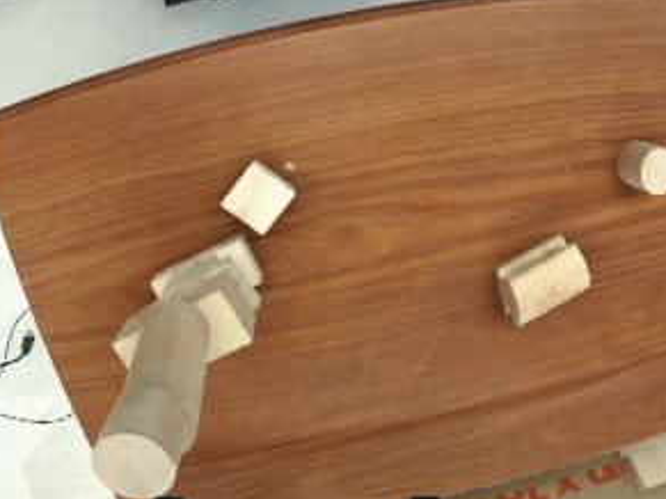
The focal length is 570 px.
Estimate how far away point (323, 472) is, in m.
0.39
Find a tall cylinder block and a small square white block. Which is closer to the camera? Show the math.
Tall cylinder block: pixel (168, 342), depth ≈ 22.1 cm
Small square white block: pixel (262, 188), depth ≈ 30.3 cm
Comparison: 22.1 < 30.3
Closer to the camera: tall cylinder block
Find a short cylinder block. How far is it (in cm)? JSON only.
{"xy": [653, 170], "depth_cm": 28.6}
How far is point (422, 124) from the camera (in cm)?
30.7
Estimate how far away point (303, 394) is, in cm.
36.8
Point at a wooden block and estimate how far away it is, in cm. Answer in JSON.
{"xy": [561, 271], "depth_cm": 30.8}
